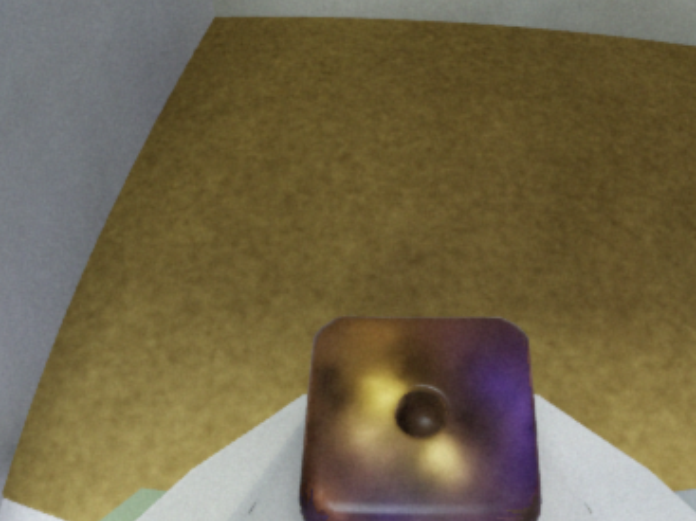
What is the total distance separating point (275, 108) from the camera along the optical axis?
31.3 centimetres

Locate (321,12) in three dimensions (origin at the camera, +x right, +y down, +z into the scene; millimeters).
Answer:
(-19, -155, 365)

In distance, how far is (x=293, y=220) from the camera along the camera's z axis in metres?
0.27

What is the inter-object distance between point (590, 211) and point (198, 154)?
0.19 m

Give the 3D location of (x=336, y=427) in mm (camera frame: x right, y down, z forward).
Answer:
(-2, 26, 93)

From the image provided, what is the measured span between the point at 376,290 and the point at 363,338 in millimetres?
140

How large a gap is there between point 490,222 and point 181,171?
14.8 cm

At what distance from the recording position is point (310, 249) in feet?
0.84

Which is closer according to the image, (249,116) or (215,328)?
(215,328)

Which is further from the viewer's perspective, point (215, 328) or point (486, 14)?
point (486, 14)

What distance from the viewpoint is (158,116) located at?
31.7cm

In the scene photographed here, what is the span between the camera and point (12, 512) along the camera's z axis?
19.3 centimetres

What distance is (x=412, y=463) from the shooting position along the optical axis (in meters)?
0.09

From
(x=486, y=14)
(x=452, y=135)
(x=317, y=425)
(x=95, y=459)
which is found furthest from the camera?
(x=486, y=14)

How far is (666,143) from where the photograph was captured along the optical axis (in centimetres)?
28.3

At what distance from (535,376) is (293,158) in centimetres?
15.1

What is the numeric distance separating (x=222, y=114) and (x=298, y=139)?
0.05 m

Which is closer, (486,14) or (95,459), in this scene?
(95,459)

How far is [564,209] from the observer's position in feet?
0.85

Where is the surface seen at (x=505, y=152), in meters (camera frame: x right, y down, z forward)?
(0.075, -0.051, 0.284)

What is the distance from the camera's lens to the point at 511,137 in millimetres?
290

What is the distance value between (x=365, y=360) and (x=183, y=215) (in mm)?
193

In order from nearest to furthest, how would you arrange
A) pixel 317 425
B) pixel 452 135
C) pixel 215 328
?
pixel 317 425, pixel 215 328, pixel 452 135
